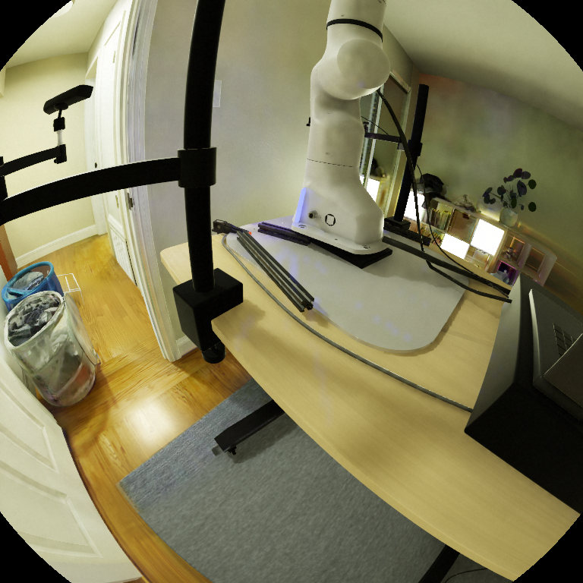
> For pixel (x=345, y=80) and pixel (x=189, y=130), which is farther from the camera?
Comparing pixel (x=345, y=80) with pixel (x=189, y=130), the object at greater depth is pixel (x=345, y=80).
> For pixel (x=332, y=67) and pixel (x=533, y=407), which is farther from the camera?
Comparing pixel (x=332, y=67) with pixel (x=533, y=407), the object at greater depth is pixel (x=332, y=67).
> For pixel (x=531, y=427) and pixel (x=379, y=33), which is farther from the camera?
Comparing pixel (x=531, y=427) with pixel (x=379, y=33), the object at greater depth is pixel (x=379, y=33).
> How far from the camera would you say pixel (x=212, y=183) is? No need to be exact.
From the lens, pixel (x=212, y=183) is about 23 cm away.
> How far from pixel (x=345, y=80) is pixel (x=212, y=183)? No need to be exact.
A straight line from pixel (x=212, y=183) to pixel (x=345, y=80) would be 28 cm long.
> Pixel (x=189, y=130) and pixel (x=531, y=427): distance? No need to be exact.
The distance separating pixel (x=189, y=130) and pixel (x=531, y=427) is roughly 43 cm.
> How far off is pixel (x=332, y=67) from pixel (x=379, y=33)? No need to be exact.
As the crow flies, pixel (x=379, y=33) to pixel (x=332, y=67) is 15 cm.
